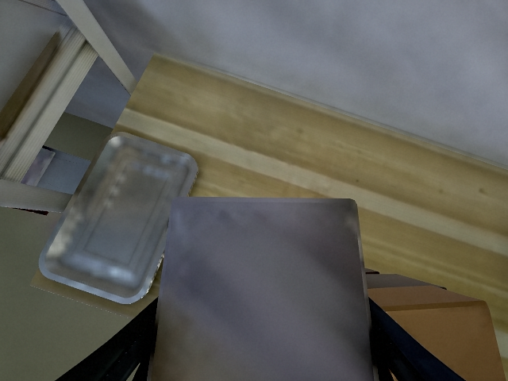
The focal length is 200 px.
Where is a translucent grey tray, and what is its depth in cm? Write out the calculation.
Location: (105, 232)
Endpoints: (85, 291), (149, 140)
Apparent span = sqrt((149 - 85)^2 + (291 - 140)^2) = 164 px
Physical span: about 30.7 cm
Depth = focal length * physical span / apparent span = 200 * 30.7 / 164 = 37.4 cm
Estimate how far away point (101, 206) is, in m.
0.40
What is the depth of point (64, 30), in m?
0.32
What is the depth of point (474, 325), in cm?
13.6
